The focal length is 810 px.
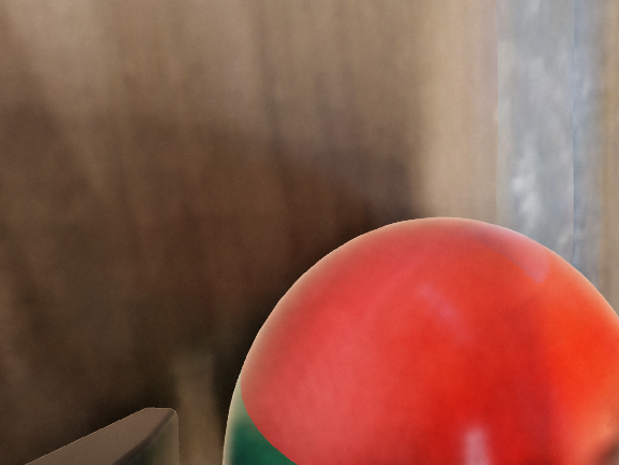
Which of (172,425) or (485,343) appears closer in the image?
(485,343)

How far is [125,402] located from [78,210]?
0.027 metres

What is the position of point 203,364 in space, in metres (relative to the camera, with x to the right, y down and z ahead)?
(-0.015, 0.019, 0.115)

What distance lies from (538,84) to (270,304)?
57 mm

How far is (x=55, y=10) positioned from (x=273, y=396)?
0.052 metres

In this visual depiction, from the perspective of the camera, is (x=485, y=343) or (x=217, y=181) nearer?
(x=485, y=343)

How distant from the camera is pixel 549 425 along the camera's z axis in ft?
0.252

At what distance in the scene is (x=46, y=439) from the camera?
0.107 m

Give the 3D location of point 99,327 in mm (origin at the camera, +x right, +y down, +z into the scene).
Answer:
(-28, 13, 107)

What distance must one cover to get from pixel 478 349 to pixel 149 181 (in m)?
0.050

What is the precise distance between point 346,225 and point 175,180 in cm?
2.7

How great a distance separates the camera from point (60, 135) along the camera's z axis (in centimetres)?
10.0

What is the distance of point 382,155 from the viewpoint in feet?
0.396

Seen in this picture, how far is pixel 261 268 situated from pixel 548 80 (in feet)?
0.189

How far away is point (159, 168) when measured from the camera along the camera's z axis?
0.106 meters

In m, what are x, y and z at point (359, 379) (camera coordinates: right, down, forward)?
(0.005, 0.015, 0.080)

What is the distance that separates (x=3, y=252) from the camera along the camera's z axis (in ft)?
0.327

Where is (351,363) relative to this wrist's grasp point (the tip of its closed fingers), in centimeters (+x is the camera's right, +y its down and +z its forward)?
(-1.2, -1.7, -2.7)

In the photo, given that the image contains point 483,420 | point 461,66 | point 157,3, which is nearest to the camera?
point 483,420

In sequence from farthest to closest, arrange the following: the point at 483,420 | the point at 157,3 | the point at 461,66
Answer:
1. the point at 461,66
2. the point at 157,3
3. the point at 483,420

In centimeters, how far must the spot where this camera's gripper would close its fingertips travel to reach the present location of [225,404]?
3.1

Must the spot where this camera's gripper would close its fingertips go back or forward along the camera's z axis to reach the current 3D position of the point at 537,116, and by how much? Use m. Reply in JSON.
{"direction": "forward", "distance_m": 0.025}

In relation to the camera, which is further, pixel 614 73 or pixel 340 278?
pixel 614 73

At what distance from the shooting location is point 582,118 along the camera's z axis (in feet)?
0.450

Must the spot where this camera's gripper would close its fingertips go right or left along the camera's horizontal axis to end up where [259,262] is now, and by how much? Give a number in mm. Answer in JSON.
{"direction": "left", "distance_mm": 24}

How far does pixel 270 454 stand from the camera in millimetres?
85

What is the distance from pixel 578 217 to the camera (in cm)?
14.2
